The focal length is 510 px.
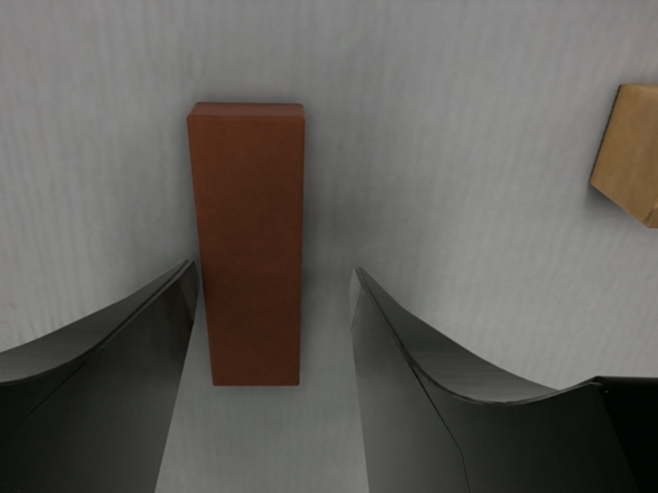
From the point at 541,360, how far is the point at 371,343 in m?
0.102

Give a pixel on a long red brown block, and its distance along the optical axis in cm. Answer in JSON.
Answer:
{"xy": [253, 273], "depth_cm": 14.4}

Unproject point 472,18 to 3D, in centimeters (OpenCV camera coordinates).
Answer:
(3.6, -5.7, 12.8)

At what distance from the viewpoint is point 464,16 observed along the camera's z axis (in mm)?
128

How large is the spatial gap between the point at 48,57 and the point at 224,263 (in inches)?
2.74

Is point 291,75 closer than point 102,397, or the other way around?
point 102,397

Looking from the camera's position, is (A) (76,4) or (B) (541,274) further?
(B) (541,274)

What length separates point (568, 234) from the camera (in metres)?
0.162

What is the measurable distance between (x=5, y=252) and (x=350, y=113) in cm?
11.4

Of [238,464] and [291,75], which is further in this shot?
[238,464]

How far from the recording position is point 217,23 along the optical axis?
0.124 m

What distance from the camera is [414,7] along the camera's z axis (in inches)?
4.95

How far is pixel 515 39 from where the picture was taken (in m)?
0.131

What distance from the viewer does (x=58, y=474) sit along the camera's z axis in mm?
72

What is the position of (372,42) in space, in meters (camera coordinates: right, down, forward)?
(0.011, -0.052, 0.129)

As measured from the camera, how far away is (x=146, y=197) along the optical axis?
14.7 cm

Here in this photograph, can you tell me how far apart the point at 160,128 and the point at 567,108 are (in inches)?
4.39

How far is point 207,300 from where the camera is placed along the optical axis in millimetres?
148
